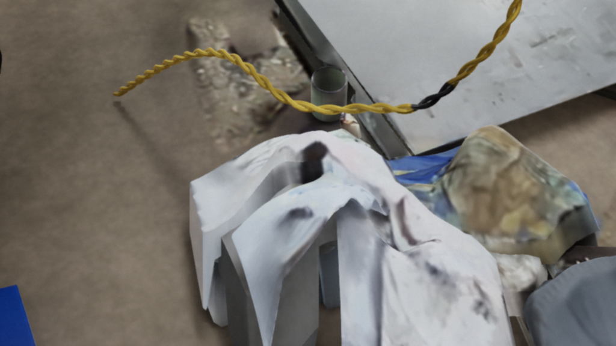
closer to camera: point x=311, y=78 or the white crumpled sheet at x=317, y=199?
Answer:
The white crumpled sheet at x=317, y=199 is in front.
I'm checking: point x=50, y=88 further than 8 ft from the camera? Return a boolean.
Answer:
false
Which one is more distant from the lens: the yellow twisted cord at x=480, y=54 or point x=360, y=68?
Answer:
Probably point x=360, y=68.
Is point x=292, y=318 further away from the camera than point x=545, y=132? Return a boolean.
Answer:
false
